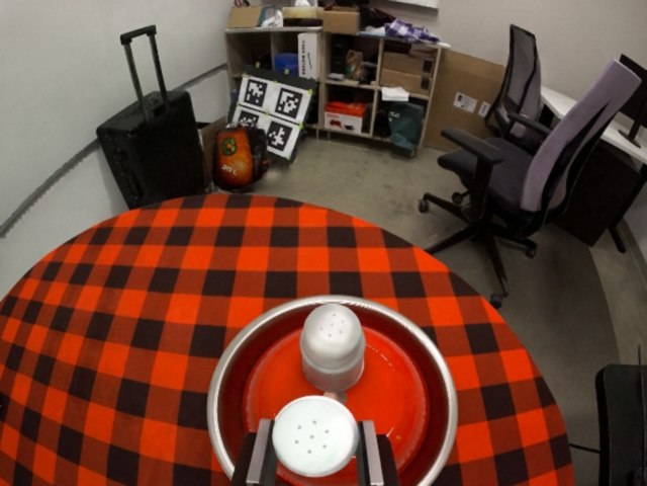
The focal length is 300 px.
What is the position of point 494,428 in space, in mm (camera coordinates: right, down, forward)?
(182, 197, 238)

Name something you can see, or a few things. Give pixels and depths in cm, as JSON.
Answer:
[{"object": "light grey shaker", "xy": [339, 329], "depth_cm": 13.9}, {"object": "white shaker", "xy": [297, 433], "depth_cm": 8.8}, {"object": "silver bowl", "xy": [439, 395], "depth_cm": 21.2}]

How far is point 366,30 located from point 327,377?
1875mm

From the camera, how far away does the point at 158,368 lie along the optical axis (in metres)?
0.278

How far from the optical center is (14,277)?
2.428ft

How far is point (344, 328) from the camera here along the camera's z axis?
0.139 m

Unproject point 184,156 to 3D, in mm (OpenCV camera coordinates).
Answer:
(-697, -433, 1345)

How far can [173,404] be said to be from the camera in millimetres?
253

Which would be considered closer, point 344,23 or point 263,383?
point 263,383

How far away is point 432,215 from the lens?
1576 mm

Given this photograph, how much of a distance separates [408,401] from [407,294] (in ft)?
0.617

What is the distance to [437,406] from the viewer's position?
210 mm

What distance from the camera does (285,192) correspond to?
1662 millimetres

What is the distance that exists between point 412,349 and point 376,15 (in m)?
1.879

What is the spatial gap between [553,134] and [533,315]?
34.55 inches

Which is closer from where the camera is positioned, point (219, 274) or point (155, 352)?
point (155, 352)

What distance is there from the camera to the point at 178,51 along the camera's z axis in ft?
4.328

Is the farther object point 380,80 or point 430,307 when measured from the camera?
point 380,80
